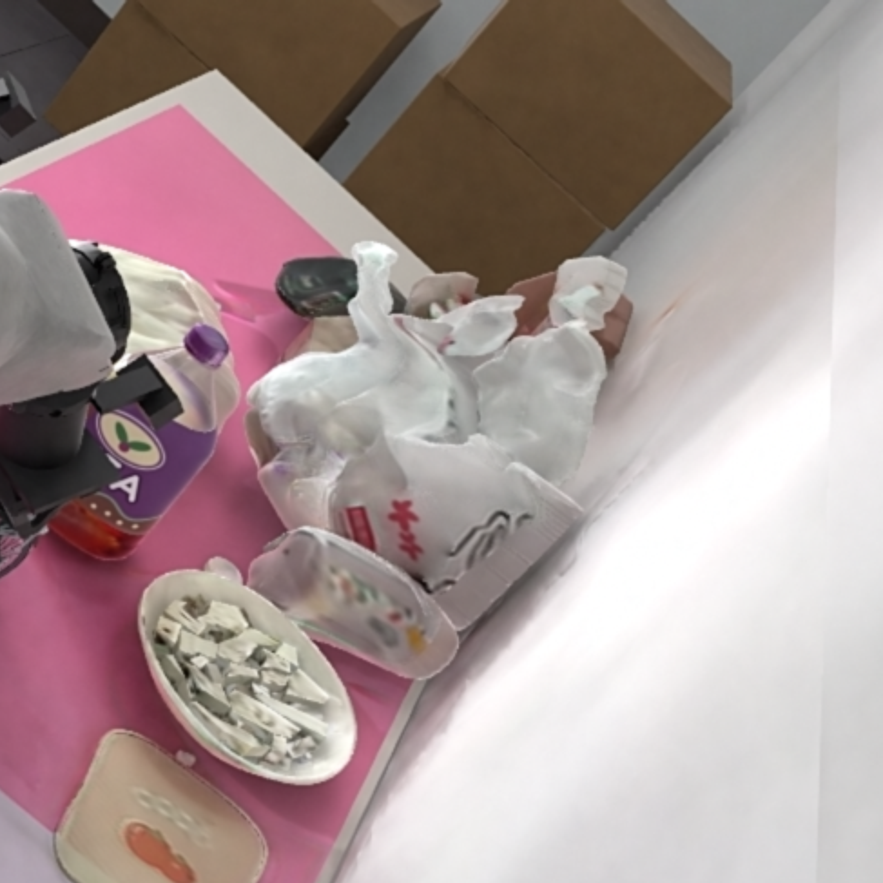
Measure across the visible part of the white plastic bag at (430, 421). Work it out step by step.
Physical size ≈ 28.8 cm
Opposite edges: (312, 351), (583, 512)
Size in the image = √((583 - 312)² + (512 - 351)²) = 315 px
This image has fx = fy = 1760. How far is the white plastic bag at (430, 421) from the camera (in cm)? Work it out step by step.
Distance from the camera = focal length · physical size / size in the image = 1760 · 28.8 / 315 = 160.9 cm
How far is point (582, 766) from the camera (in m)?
1.023
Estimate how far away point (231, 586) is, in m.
1.433
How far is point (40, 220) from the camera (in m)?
0.922
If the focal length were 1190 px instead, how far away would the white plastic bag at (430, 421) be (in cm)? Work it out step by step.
Distance from the camera = focal length · physical size / size in the image = 1190 · 28.8 / 315 = 108.8 cm
